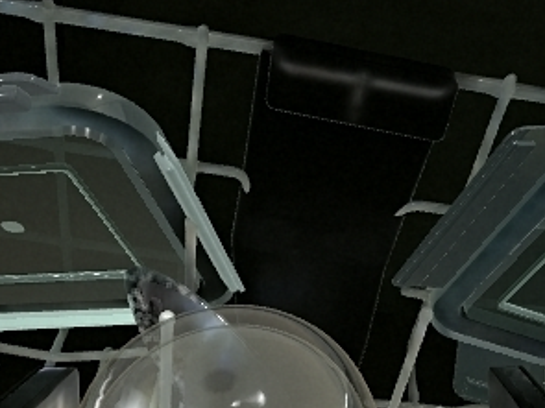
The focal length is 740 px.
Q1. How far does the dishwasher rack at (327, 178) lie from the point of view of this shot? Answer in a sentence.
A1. That's 303 mm.

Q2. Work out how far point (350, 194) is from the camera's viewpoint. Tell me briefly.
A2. Maybe 307 mm.

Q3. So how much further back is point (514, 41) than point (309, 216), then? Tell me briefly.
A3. Close to 471 mm.

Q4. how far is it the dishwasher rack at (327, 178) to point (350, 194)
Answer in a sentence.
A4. They're about 12 mm apart.

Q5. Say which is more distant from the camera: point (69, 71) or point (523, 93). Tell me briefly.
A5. Point (69, 71), by depth.

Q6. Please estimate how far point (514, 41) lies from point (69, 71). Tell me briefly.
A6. Roughly 496 mm.

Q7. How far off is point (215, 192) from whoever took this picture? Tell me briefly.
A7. 941 mm.

